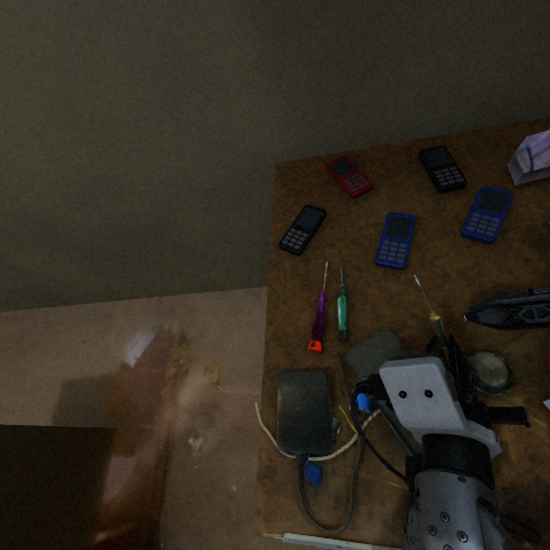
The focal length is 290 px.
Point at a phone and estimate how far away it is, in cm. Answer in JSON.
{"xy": [445, 170], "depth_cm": 54.7}
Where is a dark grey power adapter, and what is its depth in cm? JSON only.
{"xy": [297, 392], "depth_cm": 41.3}
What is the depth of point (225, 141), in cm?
67.4
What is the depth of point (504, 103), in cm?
58.9
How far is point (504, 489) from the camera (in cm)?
33.7
